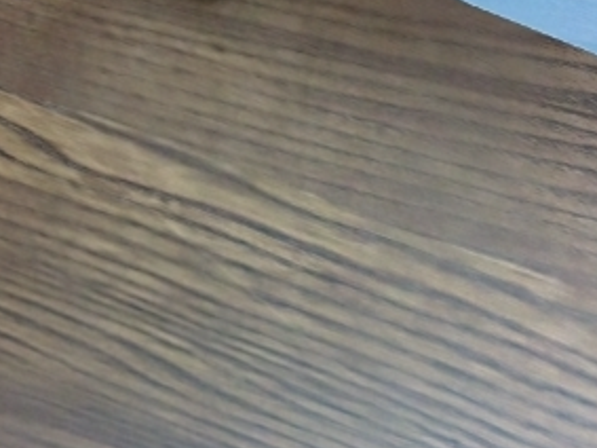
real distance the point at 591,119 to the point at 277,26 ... 0.090 meters
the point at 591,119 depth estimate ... 0.387 meters
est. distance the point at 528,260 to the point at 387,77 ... 0.062 meters
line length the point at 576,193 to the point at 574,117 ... 0.024 meters
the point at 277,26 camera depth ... 0.375 meters
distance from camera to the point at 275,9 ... 0.377 meters
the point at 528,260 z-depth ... 0.362 meters
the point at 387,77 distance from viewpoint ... 0.377 meters
